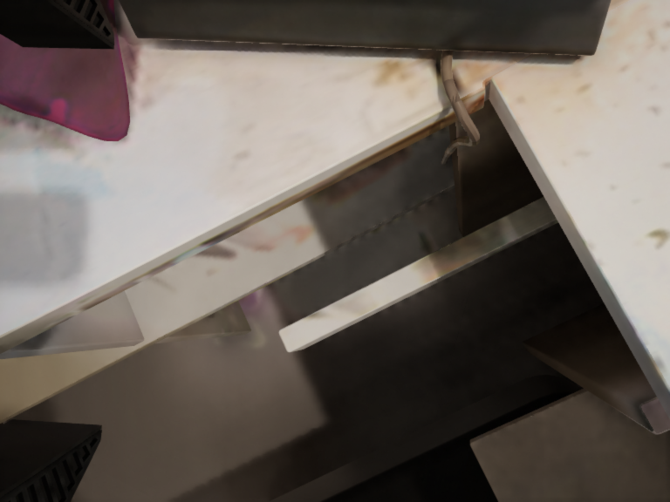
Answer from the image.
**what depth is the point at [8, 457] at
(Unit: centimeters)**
Estimated at 15.0 cm.

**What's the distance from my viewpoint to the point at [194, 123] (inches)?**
I'd estimate 14.2 in.

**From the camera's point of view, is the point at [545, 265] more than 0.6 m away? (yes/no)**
yes

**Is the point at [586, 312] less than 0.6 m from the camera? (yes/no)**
no

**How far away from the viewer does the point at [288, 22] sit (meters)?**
About 0.322 m.

